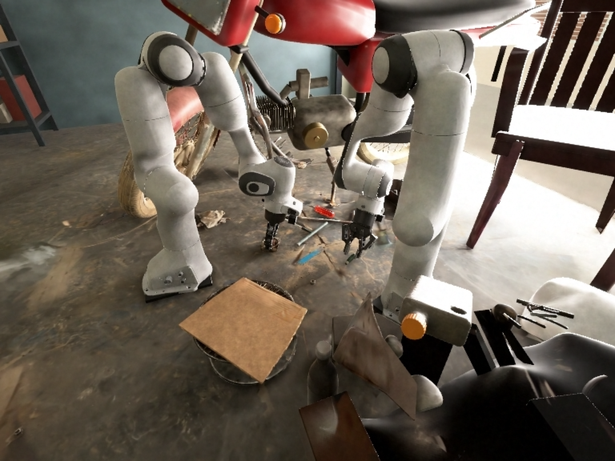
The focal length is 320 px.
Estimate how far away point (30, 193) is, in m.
1.609
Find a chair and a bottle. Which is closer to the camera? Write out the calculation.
Chair: pixel (528, 136), depth ≈ 92.4 cm
Bottle: pixel (325, 379), depth ≈ 58.4 cm
Compare the depths: 58.4 < 92.4
Closer: bottle
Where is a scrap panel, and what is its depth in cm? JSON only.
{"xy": [352, 353], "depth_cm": 58.8}
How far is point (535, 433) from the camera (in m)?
0.517
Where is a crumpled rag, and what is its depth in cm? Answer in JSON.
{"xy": [206, 218], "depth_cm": 134.3}
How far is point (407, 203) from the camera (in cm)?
69.8
